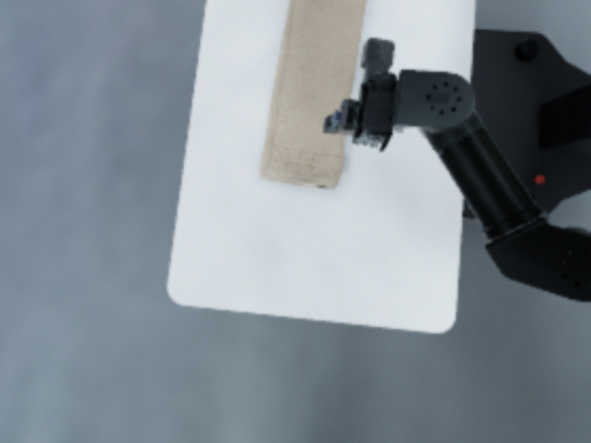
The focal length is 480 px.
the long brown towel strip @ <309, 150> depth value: 0.99m
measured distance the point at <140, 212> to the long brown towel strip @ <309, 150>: 1.02m
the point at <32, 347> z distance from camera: 1.82m
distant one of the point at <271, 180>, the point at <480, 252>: the point at <480, 252>
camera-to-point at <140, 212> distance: 1.80m
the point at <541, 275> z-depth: 0.58m
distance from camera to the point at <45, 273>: 1.81m
